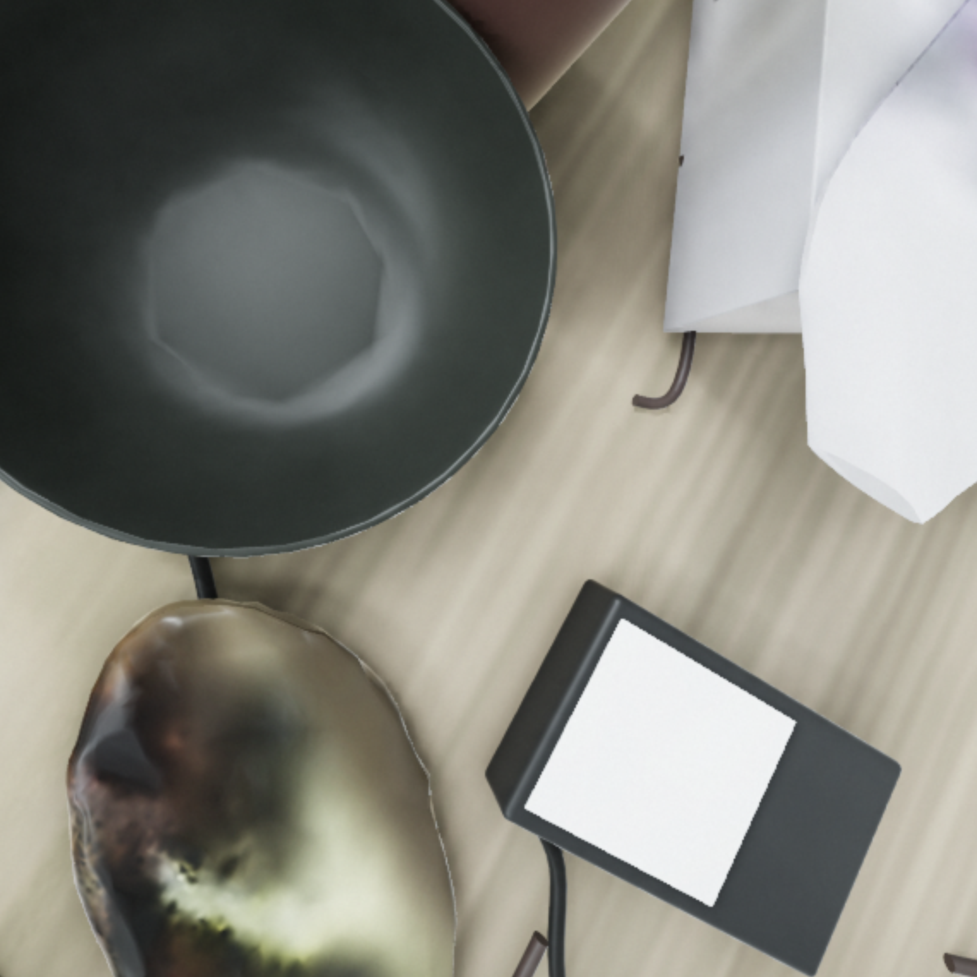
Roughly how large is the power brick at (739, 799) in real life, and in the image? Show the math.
Actual span ≈ 14.0 cm
Endpoints: (528, 688), (861, 863)
Span in pixels = √((861 - 528)² + (863 - 688)²) = 376 px
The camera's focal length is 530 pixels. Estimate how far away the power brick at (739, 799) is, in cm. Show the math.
Distance = focal length × actual span / span in pixels = 530 × 14.0 / 376 = 19.7 cm
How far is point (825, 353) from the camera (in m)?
0.14
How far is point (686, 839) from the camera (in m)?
0.19
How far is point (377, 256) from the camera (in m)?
0.20
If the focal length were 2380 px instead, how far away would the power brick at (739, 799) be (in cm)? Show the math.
Distance = focal length × actual span / span in pixels = 2380 × 14.0 / 376 = 88.6 cm
